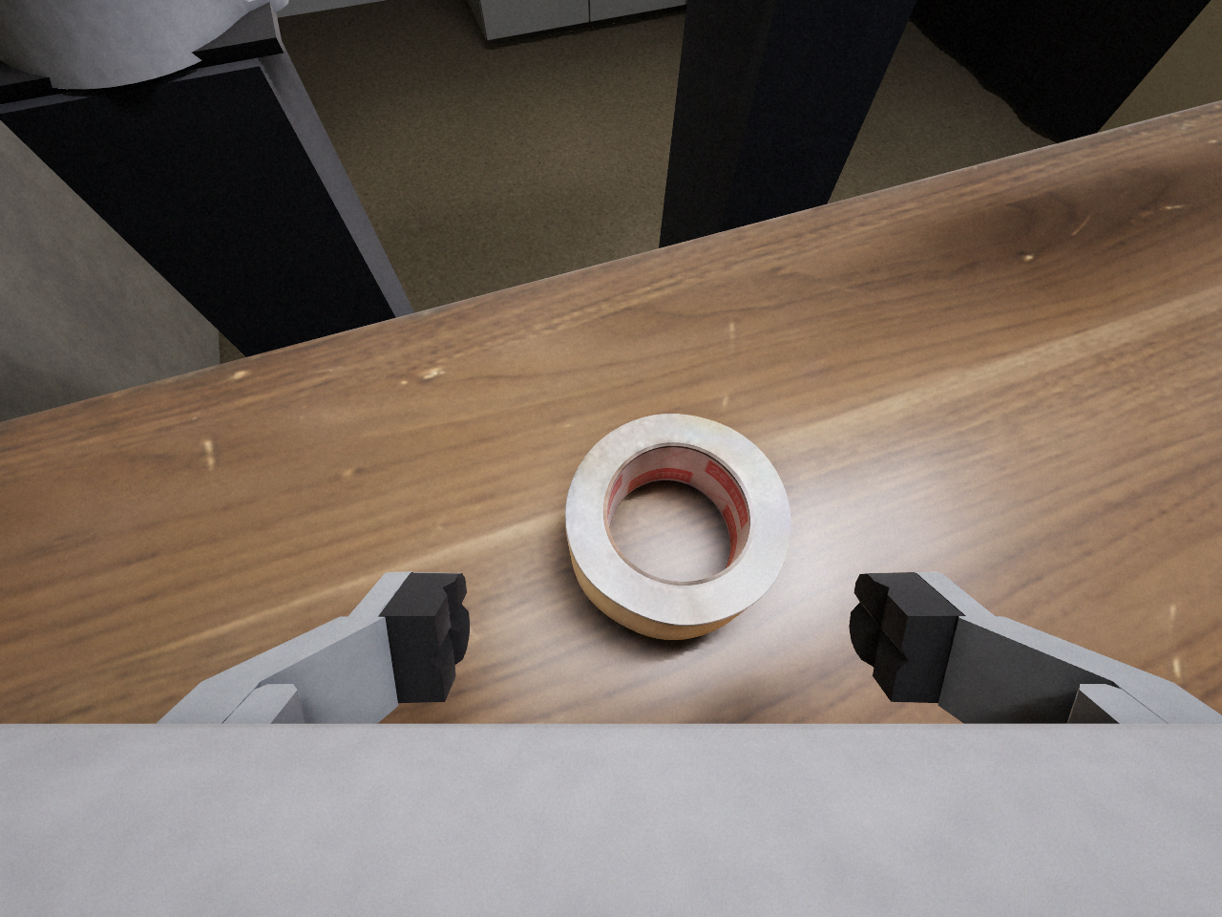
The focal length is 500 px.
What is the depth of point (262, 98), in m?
0.316
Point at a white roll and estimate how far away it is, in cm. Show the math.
Pixel: (762, 514)
Opposite edges: (677, 413), (677, 639)
Size in pixels = 639 - 413 = 226 px
True size: about 6.9 cm
Depth = focal length * true size / size in pixels = 500 * 6.9 / 226 = 15.3 cm
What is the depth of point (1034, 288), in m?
0.227
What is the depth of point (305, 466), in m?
0.185
